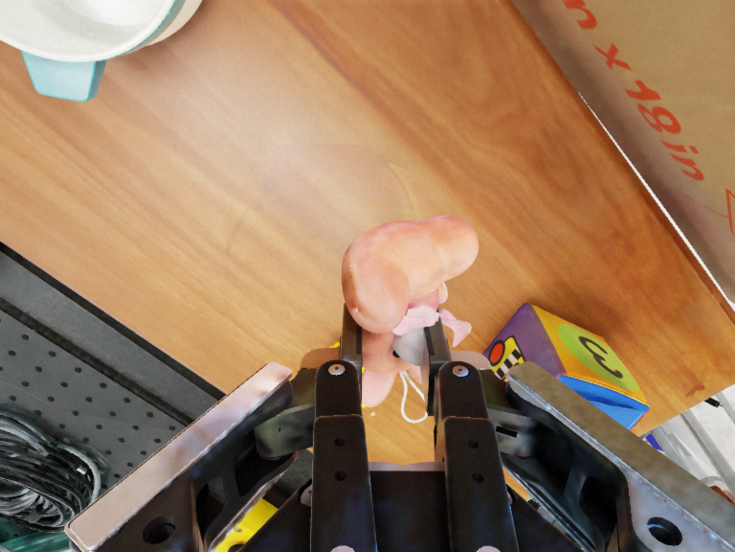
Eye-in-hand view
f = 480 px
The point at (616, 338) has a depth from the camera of 375 mm.
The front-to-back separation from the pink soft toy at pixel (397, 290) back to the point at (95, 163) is 165 mm.
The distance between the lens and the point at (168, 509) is 95 mm.
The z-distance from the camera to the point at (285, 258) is 341 mm.
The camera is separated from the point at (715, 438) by 1485 mm.
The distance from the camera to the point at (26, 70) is 282 mm.
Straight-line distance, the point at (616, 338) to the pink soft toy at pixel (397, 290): 301 mm.
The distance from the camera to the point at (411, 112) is 293 mm.
